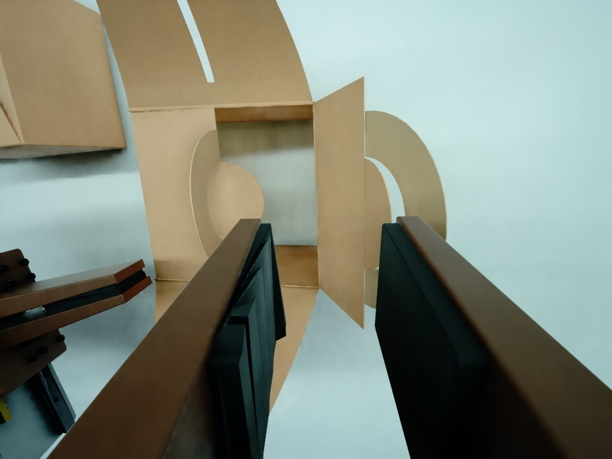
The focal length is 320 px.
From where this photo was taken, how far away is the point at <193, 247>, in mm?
175mm.
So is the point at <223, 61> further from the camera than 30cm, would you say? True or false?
False.
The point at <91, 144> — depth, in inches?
8.7in.
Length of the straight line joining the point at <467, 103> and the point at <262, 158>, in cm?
14.5cm.
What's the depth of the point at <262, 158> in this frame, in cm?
24.0cm.
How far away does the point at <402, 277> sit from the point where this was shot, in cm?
4.8cm.
